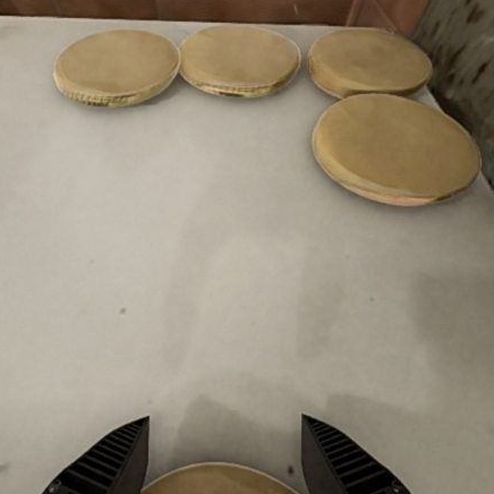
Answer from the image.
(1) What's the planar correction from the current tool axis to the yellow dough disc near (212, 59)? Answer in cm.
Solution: Left 1.4 centimeters, up 31.2 centimeters.
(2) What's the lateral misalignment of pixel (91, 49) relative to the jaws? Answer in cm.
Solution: Left 16.1 centimeters.
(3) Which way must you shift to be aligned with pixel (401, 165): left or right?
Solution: Right.
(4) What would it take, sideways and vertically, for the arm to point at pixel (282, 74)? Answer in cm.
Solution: Right 6.8 centimeters, up 28.7 centimeters.
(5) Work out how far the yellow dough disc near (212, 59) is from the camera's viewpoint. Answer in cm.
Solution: 34.8 centimeters.
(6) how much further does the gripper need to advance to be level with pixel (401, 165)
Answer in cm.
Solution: 9.5 centimeters.
